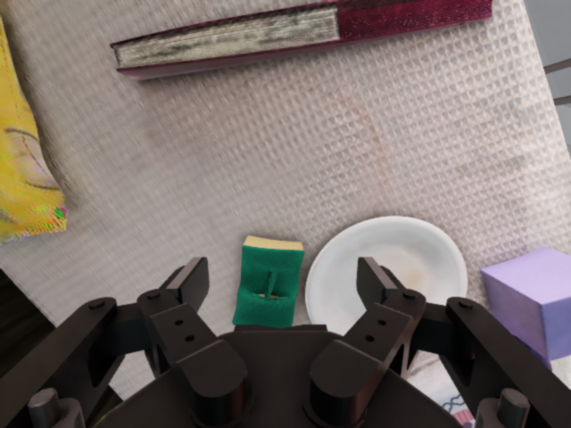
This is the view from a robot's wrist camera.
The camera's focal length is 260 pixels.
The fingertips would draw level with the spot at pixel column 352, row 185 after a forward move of 12.3 centimetres.
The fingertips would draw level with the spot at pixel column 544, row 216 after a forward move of 12.3 centimetres.
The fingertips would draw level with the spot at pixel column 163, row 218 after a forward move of 12.4 centimetres.
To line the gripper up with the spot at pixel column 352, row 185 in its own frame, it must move 3.3 centimetres up.
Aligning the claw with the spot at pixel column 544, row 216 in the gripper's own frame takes 27.5 centimetres to the right and 0.1 centimetres up.
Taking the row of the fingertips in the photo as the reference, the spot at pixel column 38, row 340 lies below it.
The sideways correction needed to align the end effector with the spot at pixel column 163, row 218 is 12.8 centimetres to the left.
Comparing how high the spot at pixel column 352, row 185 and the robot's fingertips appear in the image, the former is higher.
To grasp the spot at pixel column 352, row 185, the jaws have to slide right.
